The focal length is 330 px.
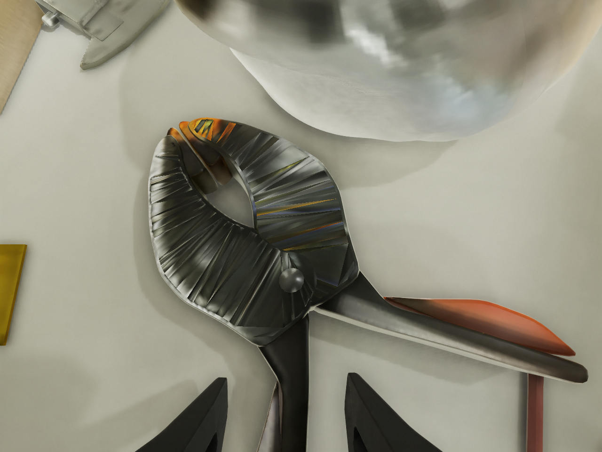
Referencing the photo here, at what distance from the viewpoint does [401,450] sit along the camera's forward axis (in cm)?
6.2

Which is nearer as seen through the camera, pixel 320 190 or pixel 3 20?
pixel 320 190

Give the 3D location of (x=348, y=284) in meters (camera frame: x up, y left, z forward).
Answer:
(-0.019, -0.016, 0.110)

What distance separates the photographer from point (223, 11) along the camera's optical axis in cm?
8.3

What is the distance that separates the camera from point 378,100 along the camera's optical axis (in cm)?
10.8

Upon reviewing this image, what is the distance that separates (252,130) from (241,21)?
4.8 centimetres

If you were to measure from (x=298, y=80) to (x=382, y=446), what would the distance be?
0.381 feet

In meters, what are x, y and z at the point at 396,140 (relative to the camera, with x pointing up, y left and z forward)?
(0.035, -0.039, 0.136)

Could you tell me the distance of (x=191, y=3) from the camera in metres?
0.09

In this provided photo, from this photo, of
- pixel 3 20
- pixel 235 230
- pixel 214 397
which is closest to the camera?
pixel 214 397

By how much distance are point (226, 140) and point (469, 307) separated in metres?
0.10

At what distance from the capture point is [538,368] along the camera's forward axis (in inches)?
3.95

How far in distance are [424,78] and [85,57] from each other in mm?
162

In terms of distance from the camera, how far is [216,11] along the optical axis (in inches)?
3.33

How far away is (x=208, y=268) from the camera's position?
11.2cm

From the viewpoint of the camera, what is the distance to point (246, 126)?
0.424ft

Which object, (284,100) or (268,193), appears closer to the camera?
(268,193)
